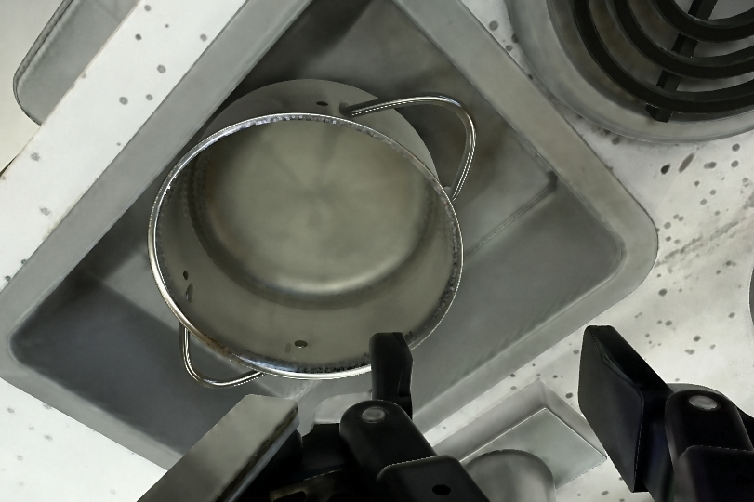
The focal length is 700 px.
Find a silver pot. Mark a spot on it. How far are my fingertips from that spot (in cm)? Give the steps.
Where the fingertips would meet: at (491, 359), depth ≈ 17.0 cm
Silver pot: at (270, 254), depth ≈ 35.9 cm
Ahead = object depth - fingertip depth = 35.9 - 17.0 = 18.9 cm
Right of the fingertips ≈ -8.7 cm
Down from the fingertips ≈ -3.7 cm
Straight-line distance = √(ahead² + right² + down²) = √(18.9² + (-8.7)² + (-3.7)²) = 21.1 cm
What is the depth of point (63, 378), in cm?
32.3
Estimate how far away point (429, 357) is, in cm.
34.6
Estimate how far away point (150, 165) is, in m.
0.256
